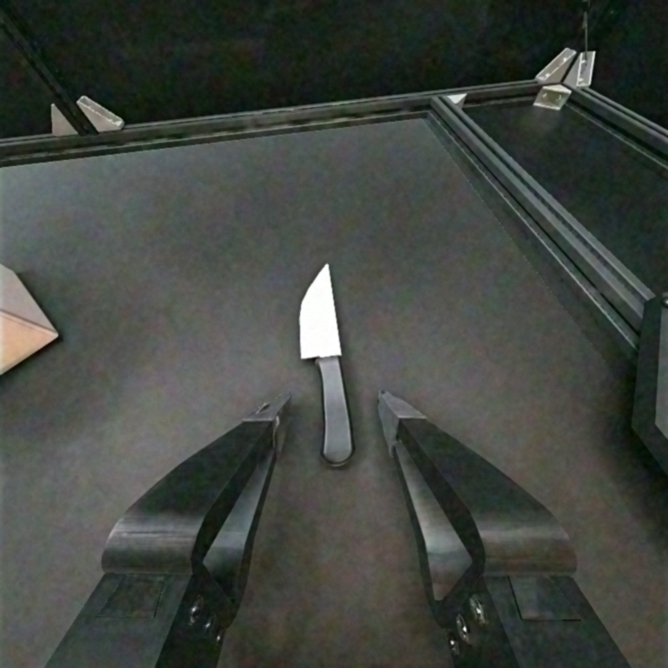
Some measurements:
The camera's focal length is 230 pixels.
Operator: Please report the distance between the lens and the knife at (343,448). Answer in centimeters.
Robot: 11.0
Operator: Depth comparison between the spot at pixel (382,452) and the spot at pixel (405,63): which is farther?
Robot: spot at pixel (405,63)
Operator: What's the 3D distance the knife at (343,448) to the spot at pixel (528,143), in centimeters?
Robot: 38.2
